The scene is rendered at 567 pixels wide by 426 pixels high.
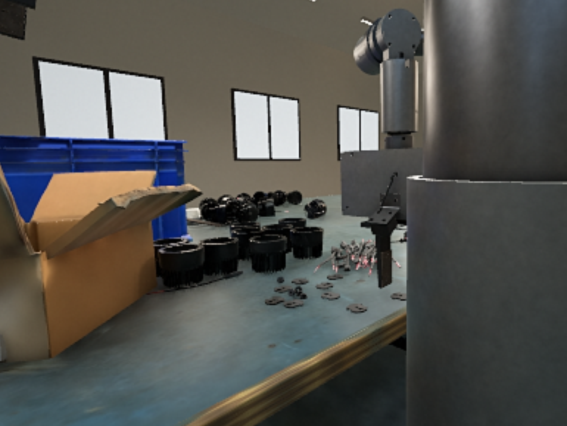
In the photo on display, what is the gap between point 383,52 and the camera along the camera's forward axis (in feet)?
1.362

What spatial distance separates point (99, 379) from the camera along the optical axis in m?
0.332

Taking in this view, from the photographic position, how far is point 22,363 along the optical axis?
37.4 centimetres

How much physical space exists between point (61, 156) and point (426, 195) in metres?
0.733

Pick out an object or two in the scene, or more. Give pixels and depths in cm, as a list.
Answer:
- black finned heat sink [262,251]: 58.9 cm
- black cup housing [190,260]: 55.2 cm

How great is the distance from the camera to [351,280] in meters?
0.529

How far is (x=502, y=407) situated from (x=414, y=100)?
0.331 meters

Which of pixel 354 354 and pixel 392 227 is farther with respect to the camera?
pixel 392 227

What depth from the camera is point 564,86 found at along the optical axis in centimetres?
13.9

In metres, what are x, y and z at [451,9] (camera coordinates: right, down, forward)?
(0.087, -0.106, 0.175)

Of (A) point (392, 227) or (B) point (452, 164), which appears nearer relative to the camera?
(B) point (452, 164)

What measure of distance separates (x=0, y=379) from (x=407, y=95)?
1.484ft

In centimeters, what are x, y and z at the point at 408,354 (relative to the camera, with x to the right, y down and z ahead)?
(8.3, 9.2, 23.0)

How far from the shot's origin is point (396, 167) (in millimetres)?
407

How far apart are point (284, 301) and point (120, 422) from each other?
22.6 centimetres

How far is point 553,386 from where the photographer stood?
148 millimetres

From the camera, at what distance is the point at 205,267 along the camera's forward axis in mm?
602

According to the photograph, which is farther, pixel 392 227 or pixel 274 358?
pixel 392 227
